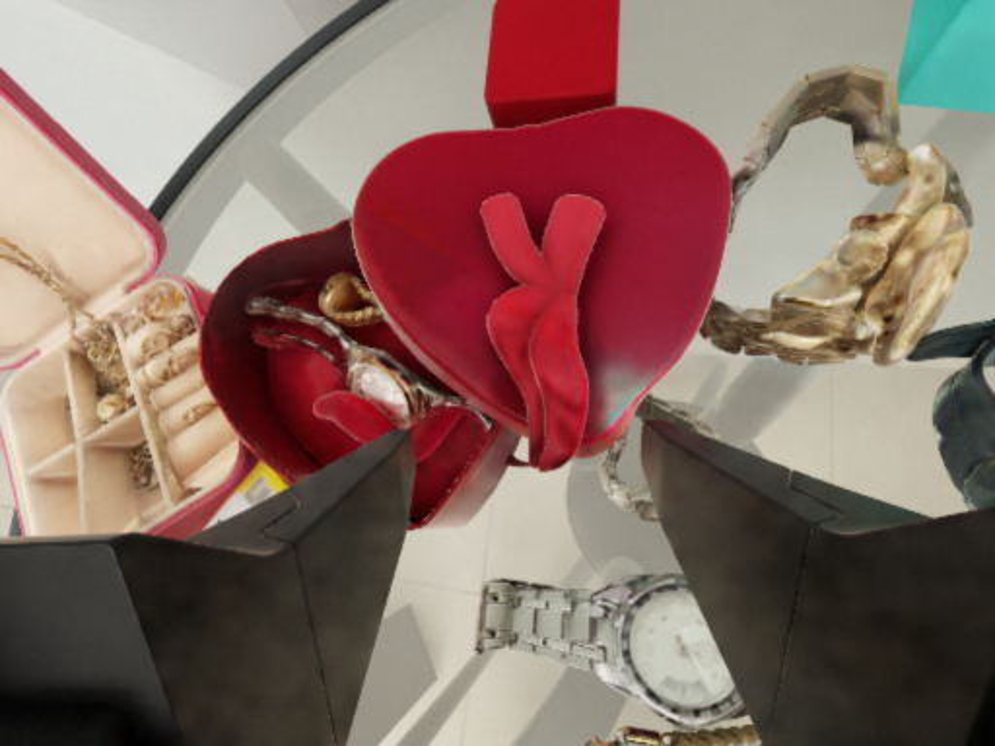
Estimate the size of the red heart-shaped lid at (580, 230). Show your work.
Actual size: about 12.9 cm
Endpoints: (423, 364), (698, 130)
Size in pixels = sqrt((698 - 423)^2 + (364 - 130)^2) = 361 px
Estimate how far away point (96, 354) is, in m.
0.239
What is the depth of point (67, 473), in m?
0.235
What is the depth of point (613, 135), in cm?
18.0
